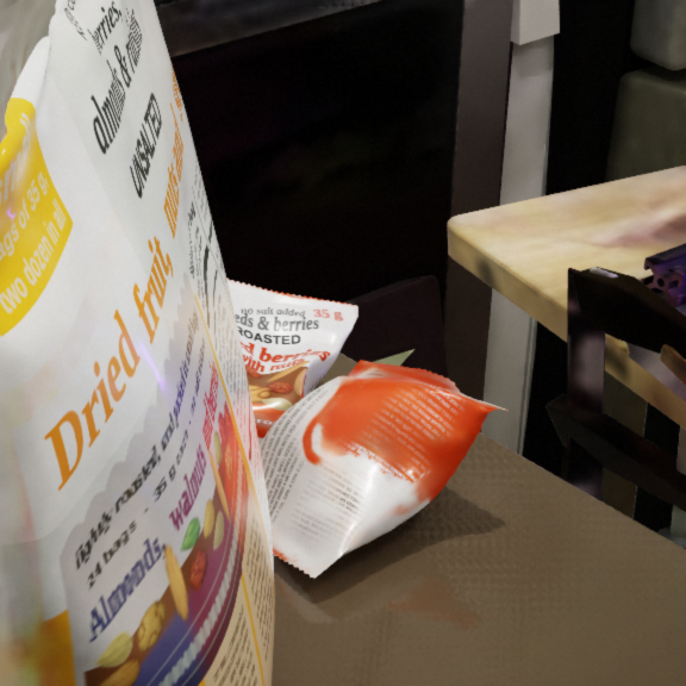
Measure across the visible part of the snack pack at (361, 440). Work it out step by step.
Physical span ~ 6.2 cm
Endpoints: (324, 384), (411, 516)
Span in pixels = sqrt((411 - 324)**2 + (516 - 384)**2) = 158 px
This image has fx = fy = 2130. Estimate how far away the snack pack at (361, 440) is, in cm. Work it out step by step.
Distance from the camera = focal length * physical span / span in pixels = 2130 * 6.2 / 158 = 83.6 cm
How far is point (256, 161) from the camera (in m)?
1.844
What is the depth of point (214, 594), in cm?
55.2
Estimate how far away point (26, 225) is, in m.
0.467
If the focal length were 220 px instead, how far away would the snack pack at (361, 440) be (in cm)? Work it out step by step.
Distance from the camera = focal length * physical span / span in pixels = 220 * 6.2 / 158 = 8.6 cm
